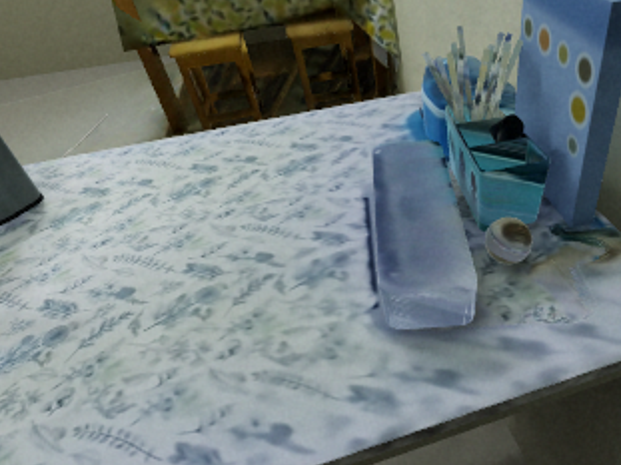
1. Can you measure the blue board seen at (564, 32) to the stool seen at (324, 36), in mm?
1868
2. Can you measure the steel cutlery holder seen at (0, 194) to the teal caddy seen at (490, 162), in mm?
726
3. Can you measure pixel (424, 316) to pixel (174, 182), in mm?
520
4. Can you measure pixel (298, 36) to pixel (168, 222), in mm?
1668
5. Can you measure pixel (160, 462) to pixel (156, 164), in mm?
552
